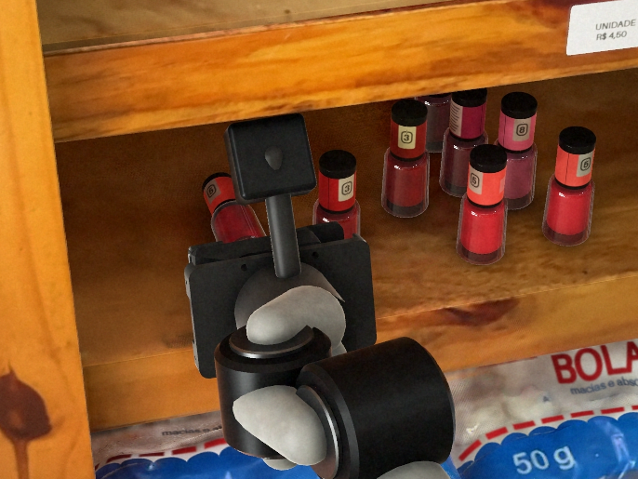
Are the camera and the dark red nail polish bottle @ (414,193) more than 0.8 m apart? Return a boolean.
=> True
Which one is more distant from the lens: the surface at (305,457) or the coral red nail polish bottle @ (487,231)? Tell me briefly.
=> The coral red nail polish bottle @ (487,231).
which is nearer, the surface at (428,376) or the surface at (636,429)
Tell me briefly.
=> Looks like the surface at (428,376).
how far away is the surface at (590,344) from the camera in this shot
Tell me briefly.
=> Estimated at 1.099 m.
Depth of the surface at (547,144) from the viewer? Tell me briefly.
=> Maybe 1.171 m.
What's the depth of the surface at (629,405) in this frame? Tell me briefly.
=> Close to 1.185 m.
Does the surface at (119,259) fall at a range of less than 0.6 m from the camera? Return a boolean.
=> False
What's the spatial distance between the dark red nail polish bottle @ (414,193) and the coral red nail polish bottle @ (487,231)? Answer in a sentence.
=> My estimate is 0.062 m.
